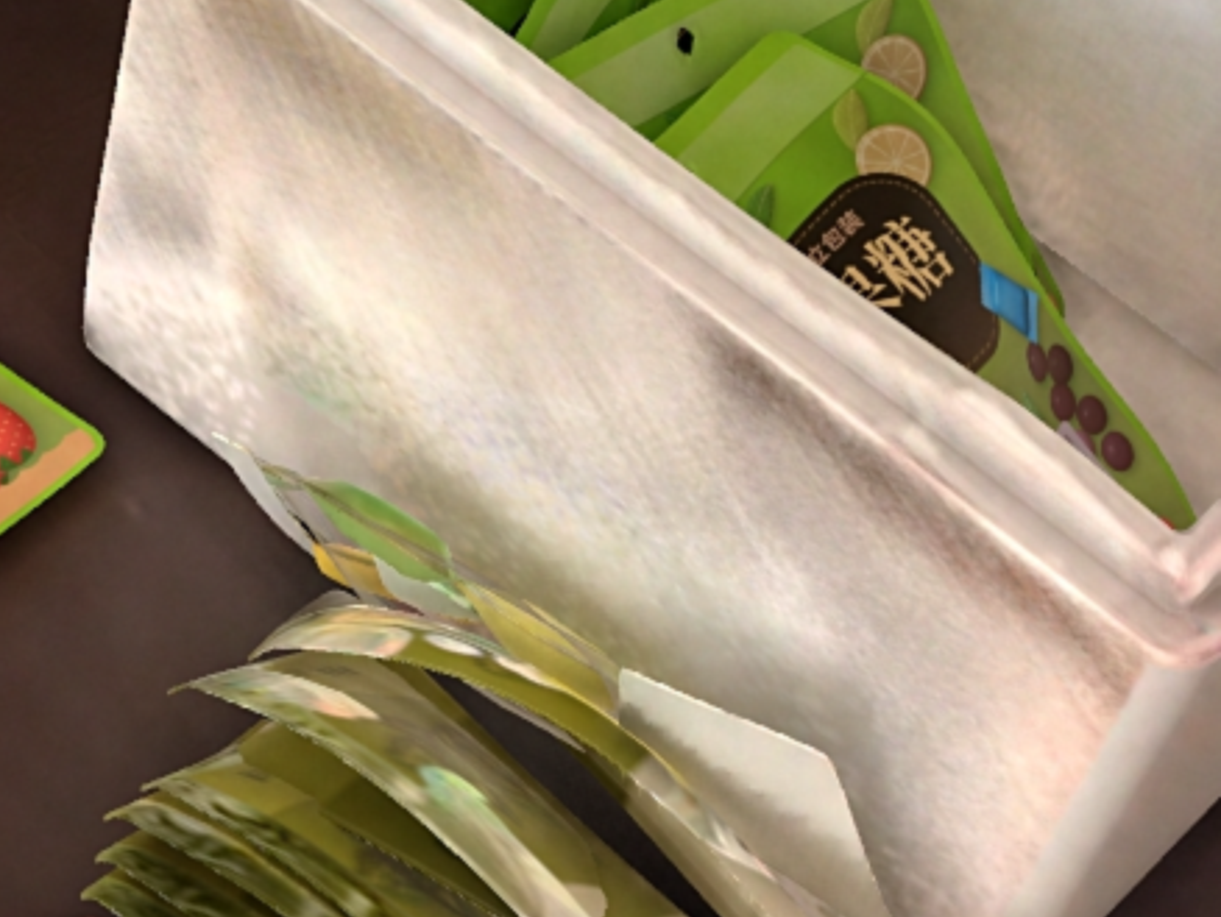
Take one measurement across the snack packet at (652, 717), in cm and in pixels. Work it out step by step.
Actual size ≈ 15.4 cm
Edge pixels: (276, 465), (869, 863)
Size in the image = √((869 − 276)² + (863 − 465)²) = 714 px
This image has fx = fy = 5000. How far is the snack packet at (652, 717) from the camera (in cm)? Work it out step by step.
Depth = focal length × actual size / size in the image = 5000 × 15.4 / 714 = 107.8 cm
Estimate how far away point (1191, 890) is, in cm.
114.2
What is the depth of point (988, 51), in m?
1.205
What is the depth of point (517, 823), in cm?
107.1
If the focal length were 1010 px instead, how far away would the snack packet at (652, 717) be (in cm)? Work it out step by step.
Depth = focal length × actual size / size in the image = 1010 × 15.4 / 714 = 21.8 cm
